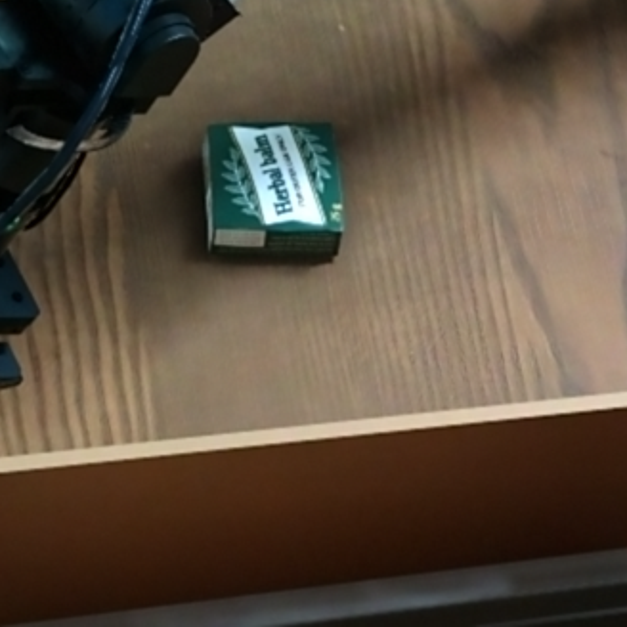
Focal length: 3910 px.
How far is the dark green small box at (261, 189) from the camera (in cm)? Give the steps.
Real size ~ 6.6 cm
Edge pixels: (205, 189), (339, 189)
Size in pixels = 339 - 205 = 134 px
Depth = focal length * real size / size in pixels = 3910 * 6.6 / 134 = 192.6 cm
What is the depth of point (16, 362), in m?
1.759
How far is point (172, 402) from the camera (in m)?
1.836
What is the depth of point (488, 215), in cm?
190.5
